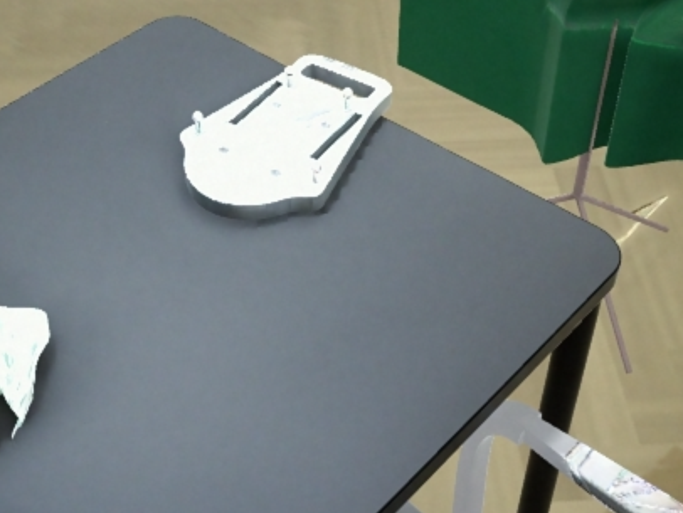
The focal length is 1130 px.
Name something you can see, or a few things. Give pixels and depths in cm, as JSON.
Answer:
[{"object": "white plate", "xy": [281, 118], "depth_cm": 129.1}]

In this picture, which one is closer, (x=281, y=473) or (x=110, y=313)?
(x=281, y=473)

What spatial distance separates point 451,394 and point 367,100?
41.7 centimetres

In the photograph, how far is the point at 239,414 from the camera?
102.3 cm

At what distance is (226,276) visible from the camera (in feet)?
3.752

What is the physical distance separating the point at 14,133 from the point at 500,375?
635mm

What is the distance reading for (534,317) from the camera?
1109mm

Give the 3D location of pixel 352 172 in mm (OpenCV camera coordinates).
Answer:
(12, -93, 1258)

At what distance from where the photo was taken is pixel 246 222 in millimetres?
1199

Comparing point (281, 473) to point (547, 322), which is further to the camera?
point (547, 322)

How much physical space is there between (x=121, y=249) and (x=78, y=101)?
10.54 inches

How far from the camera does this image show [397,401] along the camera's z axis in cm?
103.6

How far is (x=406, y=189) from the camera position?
1.239 meters

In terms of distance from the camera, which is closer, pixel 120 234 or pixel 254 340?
pixel 254 340

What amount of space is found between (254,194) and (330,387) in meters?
0.255

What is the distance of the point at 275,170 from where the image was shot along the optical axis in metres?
1.228

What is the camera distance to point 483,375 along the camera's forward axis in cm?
105.7

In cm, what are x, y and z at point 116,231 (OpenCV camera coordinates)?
(-23.7, -2.7, 118.9)
